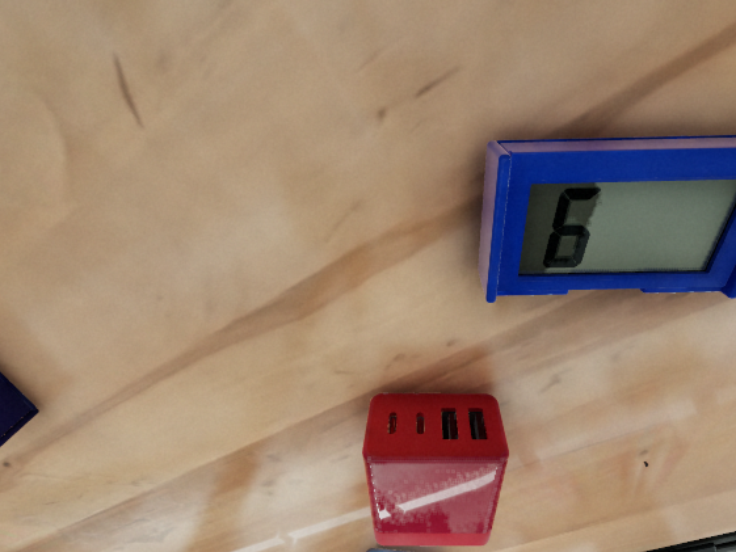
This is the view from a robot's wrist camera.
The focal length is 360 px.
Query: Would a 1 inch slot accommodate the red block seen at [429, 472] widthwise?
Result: no
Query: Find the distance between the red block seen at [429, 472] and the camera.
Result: about 4.3 inches
